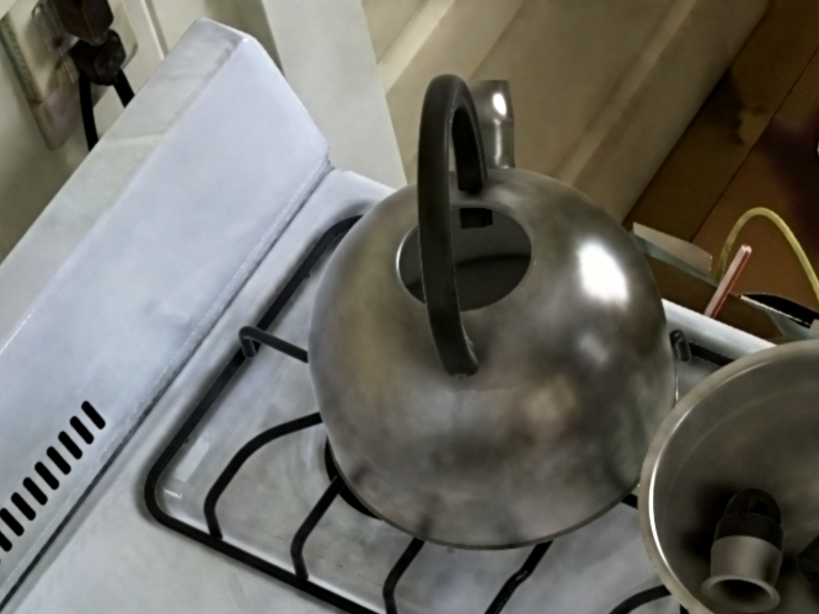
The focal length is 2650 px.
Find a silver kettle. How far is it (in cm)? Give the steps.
Position in the image: (470, 321)
Opposite edges: (396, 527), (584, 194)
Size in the image = √((584 − 396)² + (527 − 194)²) = 382 px
Real size ≈ 19.7 cm
Distance = focal length × real size ÷ size in the image = 2650 × 19.7 ÷ 382 = 136.7 cm
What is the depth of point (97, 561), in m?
1.441
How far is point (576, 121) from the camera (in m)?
2.477
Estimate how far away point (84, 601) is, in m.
1.430
